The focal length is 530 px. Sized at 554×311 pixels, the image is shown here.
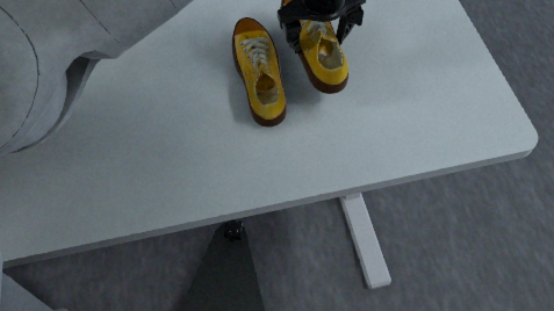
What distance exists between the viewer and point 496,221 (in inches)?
64.47

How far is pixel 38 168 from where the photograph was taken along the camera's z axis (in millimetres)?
896

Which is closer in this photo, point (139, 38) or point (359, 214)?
point (139, 38)

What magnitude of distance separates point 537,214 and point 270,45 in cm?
113.9

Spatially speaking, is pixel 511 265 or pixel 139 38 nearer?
pixel 139 38

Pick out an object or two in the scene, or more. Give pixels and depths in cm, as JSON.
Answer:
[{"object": "yellow sneaker", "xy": [251, 65], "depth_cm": 93.9}]

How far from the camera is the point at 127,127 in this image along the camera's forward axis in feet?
3.07

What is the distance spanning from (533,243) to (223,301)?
0.95 meters

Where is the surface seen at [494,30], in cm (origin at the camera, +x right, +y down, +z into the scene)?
(86.9, -49.9, 206.3)

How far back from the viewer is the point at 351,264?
5.179 ft

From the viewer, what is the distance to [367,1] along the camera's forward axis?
1090mm

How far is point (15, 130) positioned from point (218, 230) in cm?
125.9

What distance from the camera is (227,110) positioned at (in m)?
0.95

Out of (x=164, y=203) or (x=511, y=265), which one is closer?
(x=164, y=203)

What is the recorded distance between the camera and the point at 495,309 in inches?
58.95

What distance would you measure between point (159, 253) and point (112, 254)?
143 mm

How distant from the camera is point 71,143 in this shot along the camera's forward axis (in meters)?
0.92

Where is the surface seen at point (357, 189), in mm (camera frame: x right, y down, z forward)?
(133, 57, 873)
